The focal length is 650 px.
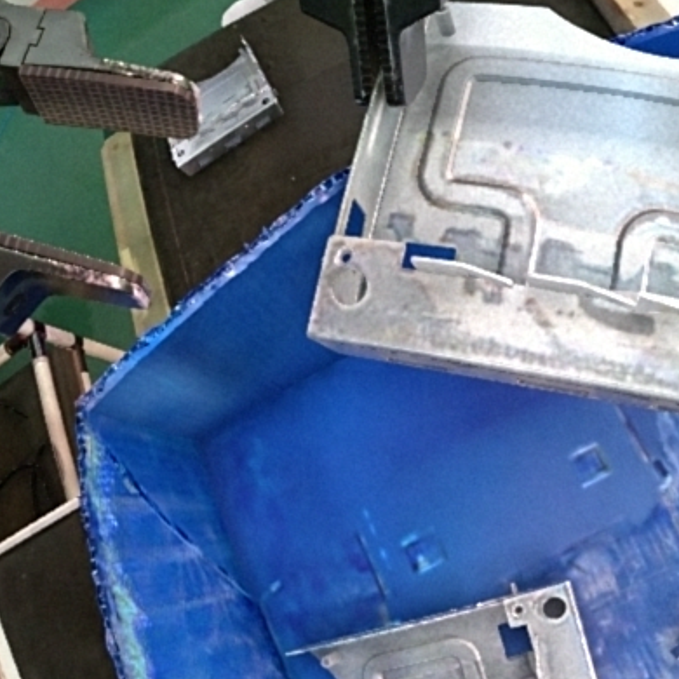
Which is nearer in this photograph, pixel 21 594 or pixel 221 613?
pixel 221 613

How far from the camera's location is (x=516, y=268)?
15.6 centimetres

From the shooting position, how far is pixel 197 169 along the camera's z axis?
1.992 ft

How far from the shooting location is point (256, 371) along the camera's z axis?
0.27 meters

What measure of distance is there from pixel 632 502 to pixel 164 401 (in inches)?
7.40

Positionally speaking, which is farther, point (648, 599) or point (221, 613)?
point (221, 613)

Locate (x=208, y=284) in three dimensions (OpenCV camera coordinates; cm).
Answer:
(-4.6, -1.9, 22.1)

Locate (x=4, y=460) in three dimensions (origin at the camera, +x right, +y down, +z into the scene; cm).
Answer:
(-65.4, 21.4, 112.8)

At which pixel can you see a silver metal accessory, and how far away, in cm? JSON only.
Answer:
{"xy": [504, 145], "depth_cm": 16.4}

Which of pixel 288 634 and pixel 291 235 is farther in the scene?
pixel 288 634

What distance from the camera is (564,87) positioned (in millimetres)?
162

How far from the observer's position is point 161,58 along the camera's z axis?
1.83 meters

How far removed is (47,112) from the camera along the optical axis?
0.13 m

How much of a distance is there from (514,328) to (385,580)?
0.511 ft

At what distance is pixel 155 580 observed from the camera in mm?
222

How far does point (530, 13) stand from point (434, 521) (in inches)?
7.44

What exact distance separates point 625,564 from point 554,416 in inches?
2.58

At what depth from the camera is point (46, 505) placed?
1071 millimetres
